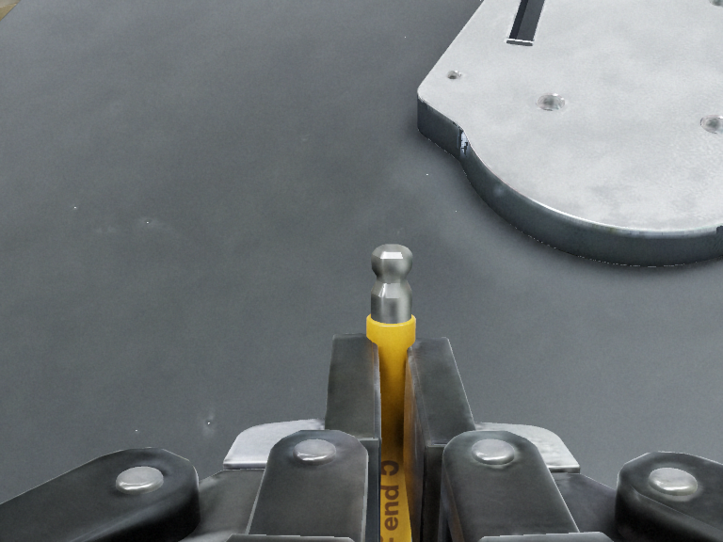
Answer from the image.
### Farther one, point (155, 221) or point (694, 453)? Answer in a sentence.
My answer is point (155, 221).

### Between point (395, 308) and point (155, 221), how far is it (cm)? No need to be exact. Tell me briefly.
~26 centimeters

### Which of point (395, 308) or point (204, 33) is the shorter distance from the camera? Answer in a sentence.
Point (395, 308) is closest.

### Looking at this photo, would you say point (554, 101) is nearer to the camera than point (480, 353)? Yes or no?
No

